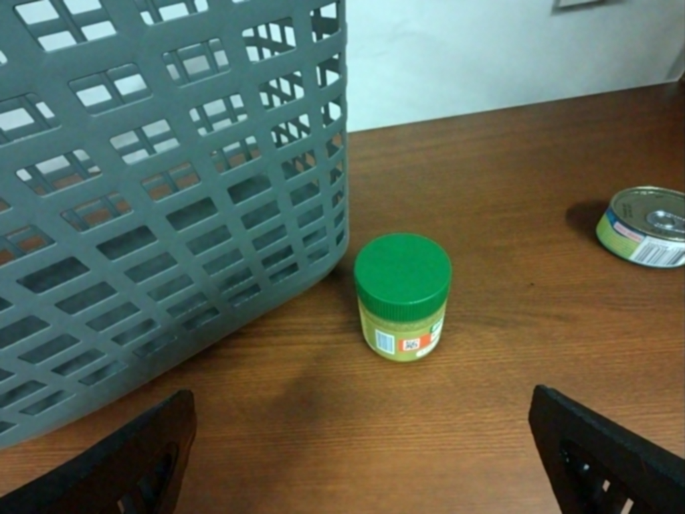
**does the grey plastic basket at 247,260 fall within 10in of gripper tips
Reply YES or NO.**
YES

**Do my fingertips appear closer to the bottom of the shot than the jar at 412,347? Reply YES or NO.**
YES

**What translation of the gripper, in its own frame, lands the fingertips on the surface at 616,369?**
7.6in right, 3.2in down, 4.4in forward

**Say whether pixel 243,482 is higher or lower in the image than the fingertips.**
lower

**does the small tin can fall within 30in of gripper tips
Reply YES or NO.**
YES

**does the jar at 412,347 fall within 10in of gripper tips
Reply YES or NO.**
YES

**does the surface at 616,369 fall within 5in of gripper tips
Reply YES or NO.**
NO

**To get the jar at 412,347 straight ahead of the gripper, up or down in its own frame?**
down

